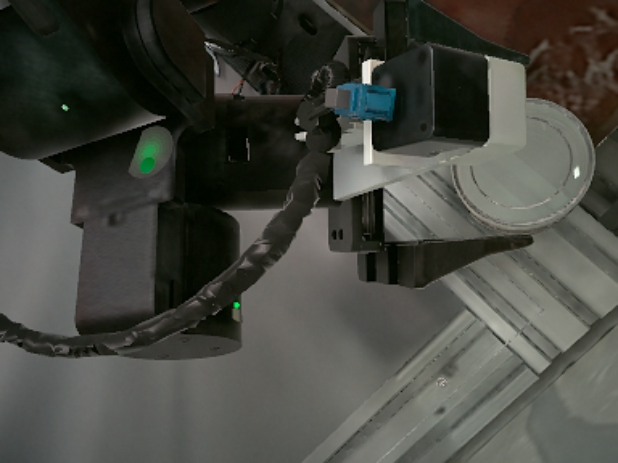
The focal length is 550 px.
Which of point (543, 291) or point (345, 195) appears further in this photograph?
point (543, 291)

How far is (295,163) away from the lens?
0.834 ft

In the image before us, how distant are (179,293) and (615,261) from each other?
26.3 cm

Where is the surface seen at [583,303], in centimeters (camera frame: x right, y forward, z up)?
(16.5, 34.3, -4.3)

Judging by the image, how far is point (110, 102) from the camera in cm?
19.0

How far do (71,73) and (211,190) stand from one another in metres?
0.09

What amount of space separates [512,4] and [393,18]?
14.8 cm

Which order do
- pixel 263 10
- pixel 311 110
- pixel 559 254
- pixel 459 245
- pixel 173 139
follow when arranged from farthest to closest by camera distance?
pixel 263 10
pixel 559 254
pixel 459 245
pixel 173 139
pixel 311 110

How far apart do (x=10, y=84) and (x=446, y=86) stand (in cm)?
14.6

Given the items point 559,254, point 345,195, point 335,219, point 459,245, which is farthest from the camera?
point 559,254

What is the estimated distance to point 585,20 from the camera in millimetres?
347

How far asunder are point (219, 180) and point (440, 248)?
10.7 centimetres

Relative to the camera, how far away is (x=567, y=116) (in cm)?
28.8

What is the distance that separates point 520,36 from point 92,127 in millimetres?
279

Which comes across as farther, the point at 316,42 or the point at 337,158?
the point at 316,42

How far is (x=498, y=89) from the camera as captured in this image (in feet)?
0.61

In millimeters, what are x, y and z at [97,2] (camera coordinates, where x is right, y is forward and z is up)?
(-70, 180, 76)

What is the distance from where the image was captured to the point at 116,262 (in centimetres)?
21.1

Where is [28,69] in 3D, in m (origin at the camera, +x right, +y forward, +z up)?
(-0.094, 0.180, 0.054)

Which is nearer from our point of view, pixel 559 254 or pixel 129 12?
pixel 129 12

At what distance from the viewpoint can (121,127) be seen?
20.7 centimetres

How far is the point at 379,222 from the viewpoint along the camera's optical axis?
279 mm

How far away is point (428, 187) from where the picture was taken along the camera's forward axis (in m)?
0.37
